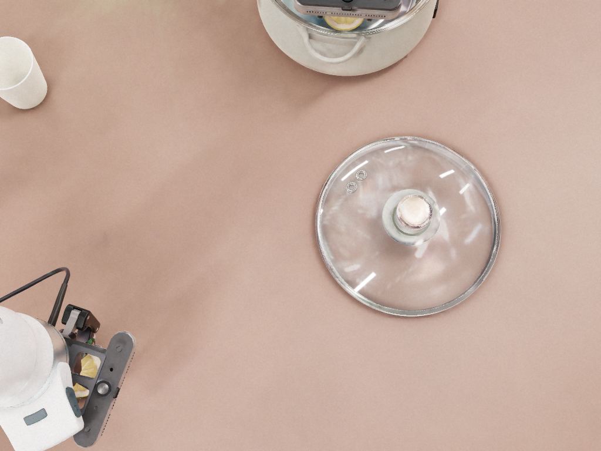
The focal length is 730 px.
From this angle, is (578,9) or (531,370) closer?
(531,370)

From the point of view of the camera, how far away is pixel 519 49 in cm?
102.2

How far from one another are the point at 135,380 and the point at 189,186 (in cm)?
26.2

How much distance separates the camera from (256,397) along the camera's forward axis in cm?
90.1

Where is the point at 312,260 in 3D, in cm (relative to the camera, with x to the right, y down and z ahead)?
(1.6, 4.6, 94.6)

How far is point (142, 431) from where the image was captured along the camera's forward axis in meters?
0.892

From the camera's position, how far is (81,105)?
1007 mm

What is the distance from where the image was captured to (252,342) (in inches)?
36.18

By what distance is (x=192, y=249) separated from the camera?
3.123 ft

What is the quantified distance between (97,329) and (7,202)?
241 millimetres

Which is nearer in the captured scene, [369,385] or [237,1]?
[369,385]

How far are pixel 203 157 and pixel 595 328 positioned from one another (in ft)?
1.824

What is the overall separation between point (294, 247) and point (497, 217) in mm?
267

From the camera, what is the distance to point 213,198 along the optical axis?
97.0 cm

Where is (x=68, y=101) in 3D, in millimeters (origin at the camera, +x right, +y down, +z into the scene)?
(-322, -172, 1009)

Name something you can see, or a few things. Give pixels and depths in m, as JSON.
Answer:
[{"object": "clear glass pot lid", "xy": [428, 239], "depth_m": 0.908}]

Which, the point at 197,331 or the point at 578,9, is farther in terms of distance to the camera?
the point at 578,9

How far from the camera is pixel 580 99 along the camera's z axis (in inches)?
39.41
